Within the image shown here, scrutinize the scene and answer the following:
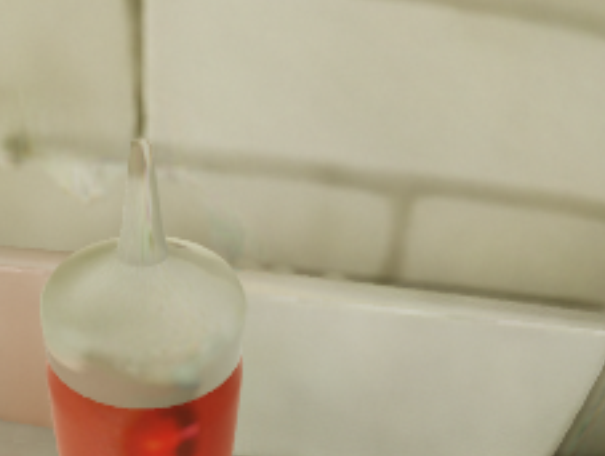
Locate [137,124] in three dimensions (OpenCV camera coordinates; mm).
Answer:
(-61, -40, 233)

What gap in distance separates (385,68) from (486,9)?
4.3 centimetres

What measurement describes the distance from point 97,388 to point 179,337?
0.071 ft

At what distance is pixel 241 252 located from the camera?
26.2 centimetres

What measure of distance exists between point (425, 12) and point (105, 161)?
0.438ft

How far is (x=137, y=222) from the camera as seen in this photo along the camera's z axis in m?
0.131

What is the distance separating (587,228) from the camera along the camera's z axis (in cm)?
25.2

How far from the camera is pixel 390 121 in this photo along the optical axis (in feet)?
0.765

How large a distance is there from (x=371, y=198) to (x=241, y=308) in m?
0.117

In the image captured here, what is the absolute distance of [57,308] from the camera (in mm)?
131

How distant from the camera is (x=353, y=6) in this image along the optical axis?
0.213 meters

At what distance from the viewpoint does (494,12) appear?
0.695ft

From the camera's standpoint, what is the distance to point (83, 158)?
0.785 ft

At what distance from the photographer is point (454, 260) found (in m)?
0.261

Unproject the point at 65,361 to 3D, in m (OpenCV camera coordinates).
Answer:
(-0.051, 0.029, 0.129)

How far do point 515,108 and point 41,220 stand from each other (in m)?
0.196

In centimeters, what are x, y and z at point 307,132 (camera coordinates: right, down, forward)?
(0.3, -3.5, 23.6)
